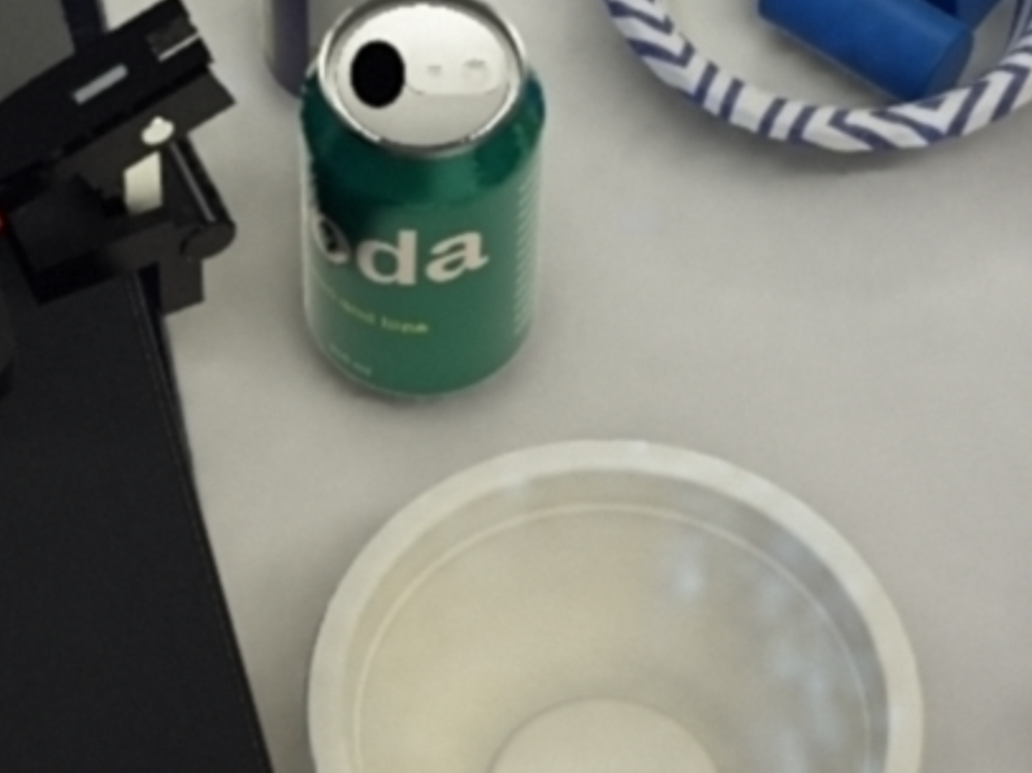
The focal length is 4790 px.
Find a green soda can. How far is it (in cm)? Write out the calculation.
Position in the image: (445, 171)
Edges: (301, 191), (542, 191)
Span in the image = 542 - 301 = 241 px
True span: about 6.5 cm
Distance from the camera = focal length * true span / span in the image = 4790 * 6.5 / 241 = 129.2 cm
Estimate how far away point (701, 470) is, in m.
1.264
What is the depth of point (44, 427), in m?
1.201
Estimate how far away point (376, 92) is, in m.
1.270
